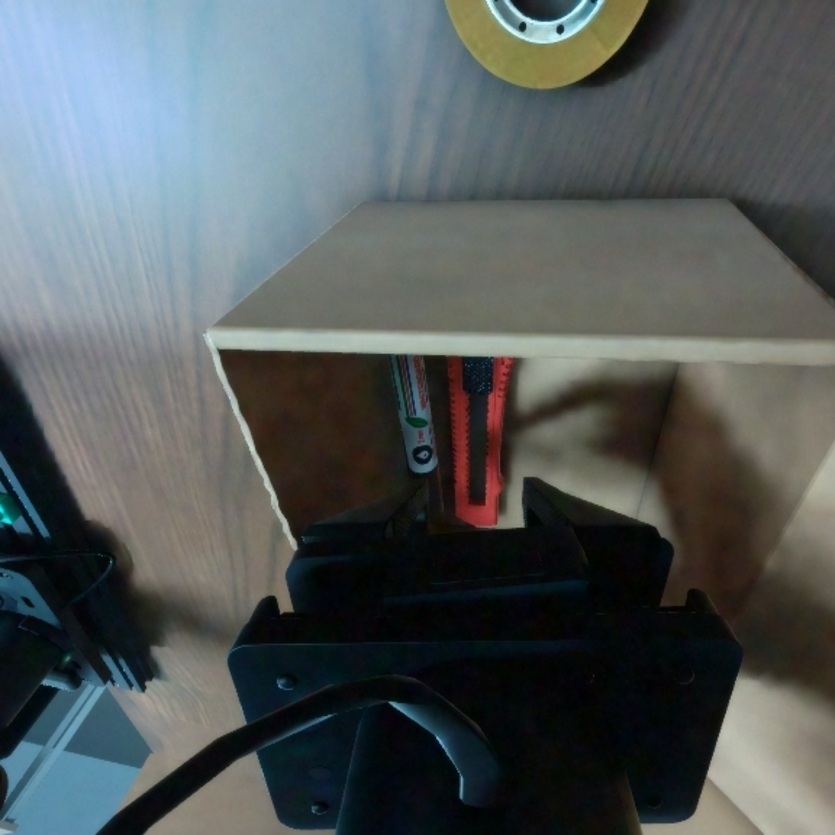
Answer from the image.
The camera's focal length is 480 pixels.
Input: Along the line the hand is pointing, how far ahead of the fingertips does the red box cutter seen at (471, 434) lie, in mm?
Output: About 40 mm
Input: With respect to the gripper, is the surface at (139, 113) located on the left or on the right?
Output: Left
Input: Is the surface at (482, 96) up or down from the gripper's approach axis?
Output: Up
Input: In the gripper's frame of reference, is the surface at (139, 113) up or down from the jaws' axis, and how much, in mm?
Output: Up 137 mm
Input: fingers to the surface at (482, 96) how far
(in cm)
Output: About 14.1 cm
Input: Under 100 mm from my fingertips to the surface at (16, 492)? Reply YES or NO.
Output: NO
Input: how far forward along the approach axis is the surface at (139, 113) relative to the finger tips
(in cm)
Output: About 3.5 cm
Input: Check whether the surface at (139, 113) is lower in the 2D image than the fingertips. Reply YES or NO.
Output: NO
